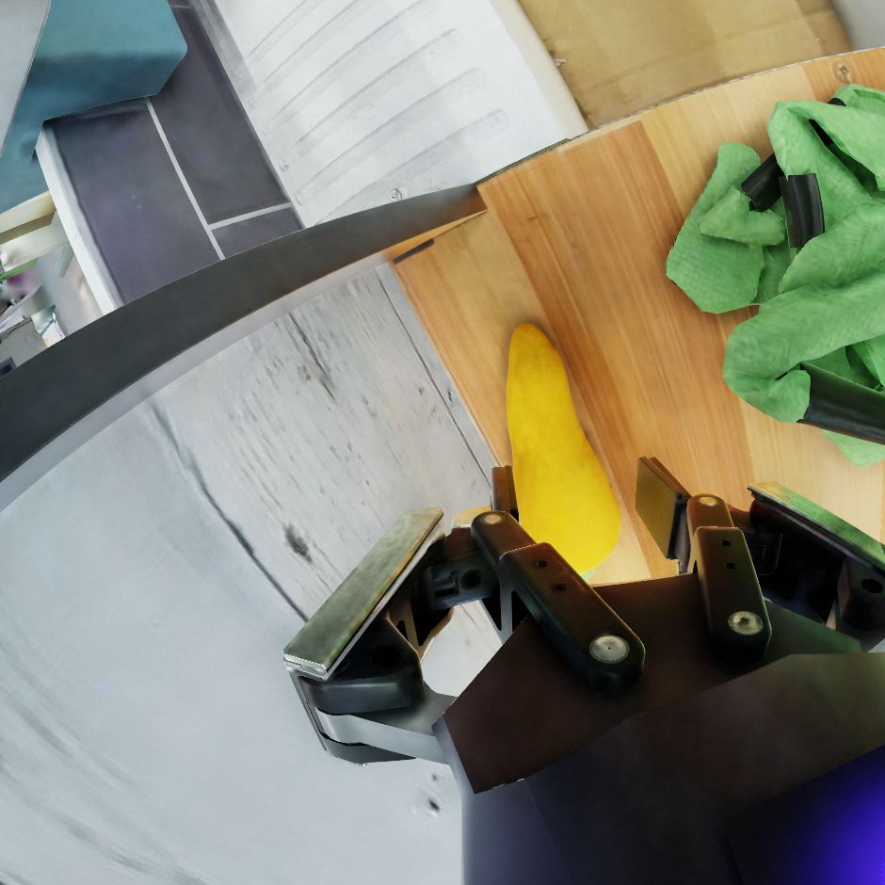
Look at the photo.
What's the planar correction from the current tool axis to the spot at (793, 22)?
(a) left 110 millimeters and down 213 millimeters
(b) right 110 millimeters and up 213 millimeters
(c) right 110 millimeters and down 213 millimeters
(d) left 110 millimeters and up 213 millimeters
b
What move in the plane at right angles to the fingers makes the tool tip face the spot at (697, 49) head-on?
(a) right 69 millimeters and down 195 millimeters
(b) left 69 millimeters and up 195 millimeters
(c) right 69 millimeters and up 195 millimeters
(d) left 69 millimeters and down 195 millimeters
c
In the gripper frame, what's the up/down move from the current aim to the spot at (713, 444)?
up 12 millimeters
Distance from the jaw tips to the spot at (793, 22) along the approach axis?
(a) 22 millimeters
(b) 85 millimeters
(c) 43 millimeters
a
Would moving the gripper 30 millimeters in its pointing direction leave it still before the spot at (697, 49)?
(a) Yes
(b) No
a
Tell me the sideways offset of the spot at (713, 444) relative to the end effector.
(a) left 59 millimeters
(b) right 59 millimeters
b
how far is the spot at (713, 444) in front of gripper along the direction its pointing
7 millimeters
